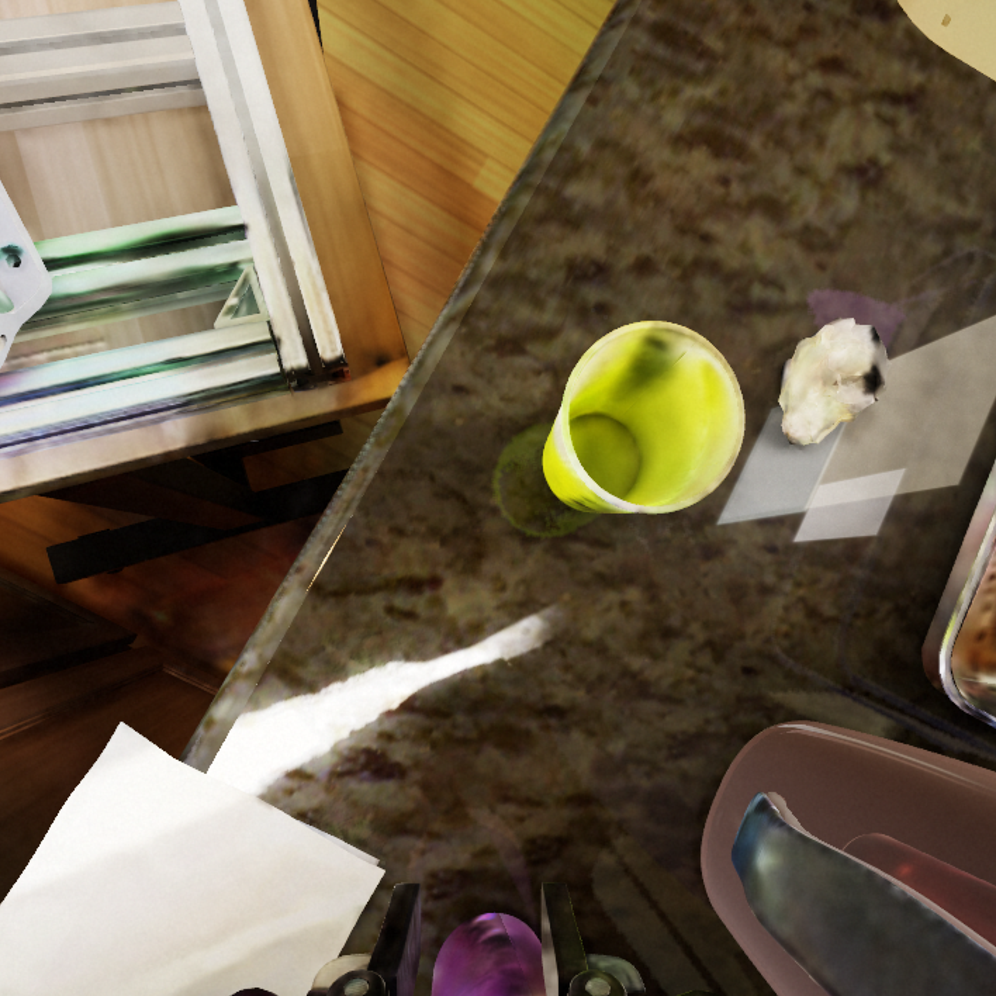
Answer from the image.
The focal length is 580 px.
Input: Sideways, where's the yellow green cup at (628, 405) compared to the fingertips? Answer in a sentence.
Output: The sideways correction needed to align the end effector with the yellow green cup at (628, 405) is 7.7 centimeters right.
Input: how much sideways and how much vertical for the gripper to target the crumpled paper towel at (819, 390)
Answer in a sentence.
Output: To aim the arm at the crumpled paper towel at (819, 390), jog it 18.2 centimeters right and 19.2 centimeters up.
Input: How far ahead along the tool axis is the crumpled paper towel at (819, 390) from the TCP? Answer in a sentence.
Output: The crumpled paper towel at (819, 390) lies ahead of the gripper tips, along the gripper axis, by 14.7 centimeters.
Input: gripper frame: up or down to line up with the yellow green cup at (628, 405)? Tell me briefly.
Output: It's up in the gripper's frame.
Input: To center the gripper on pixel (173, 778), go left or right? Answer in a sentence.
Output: To bring the tool in line with pixel (173, 778), nudge it left.
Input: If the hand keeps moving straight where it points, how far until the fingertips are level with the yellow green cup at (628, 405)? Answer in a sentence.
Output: The yellow green cup at (628, 405) lies ahead of the gripper tips, along the gripper axis, by 14.1 centimeters.
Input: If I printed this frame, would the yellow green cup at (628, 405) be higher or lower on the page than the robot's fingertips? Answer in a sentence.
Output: In the frame, the yellow green cup at (628, 405) appears higher than the robot's fingertips.
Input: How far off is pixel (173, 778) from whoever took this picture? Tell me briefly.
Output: Pixel (173, 778) sits 28.0 centimeters from the camera.
